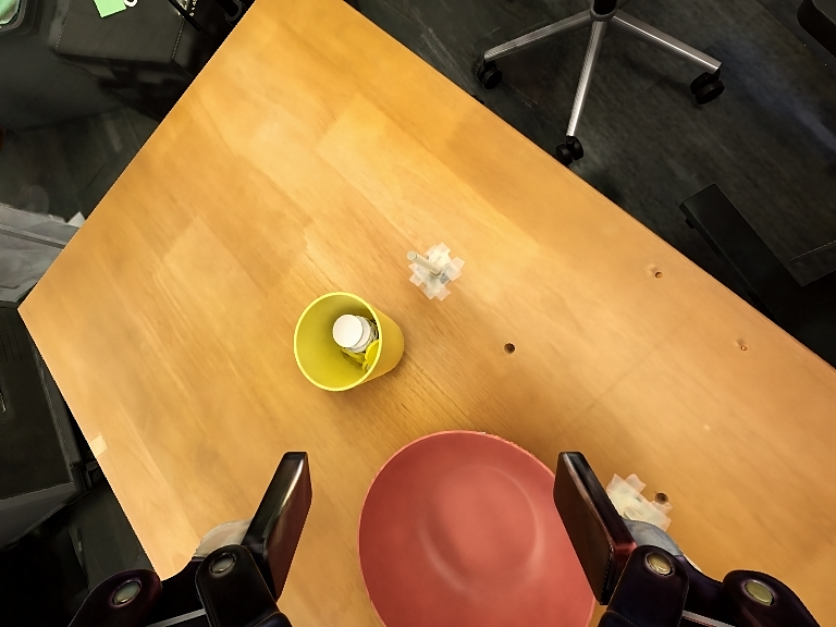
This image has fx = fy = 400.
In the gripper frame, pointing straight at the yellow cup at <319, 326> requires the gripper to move down.
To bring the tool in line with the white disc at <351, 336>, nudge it left.
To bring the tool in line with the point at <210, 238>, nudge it left.
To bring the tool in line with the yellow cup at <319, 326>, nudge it left.
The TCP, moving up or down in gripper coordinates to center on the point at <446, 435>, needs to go 103 mm down.
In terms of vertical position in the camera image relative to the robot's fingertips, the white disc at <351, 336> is further up.
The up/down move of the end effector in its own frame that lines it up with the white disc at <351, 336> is 38 mm down.
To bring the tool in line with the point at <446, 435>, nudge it right.
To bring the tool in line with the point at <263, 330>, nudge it left.
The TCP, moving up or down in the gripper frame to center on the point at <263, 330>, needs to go 67 mm down.
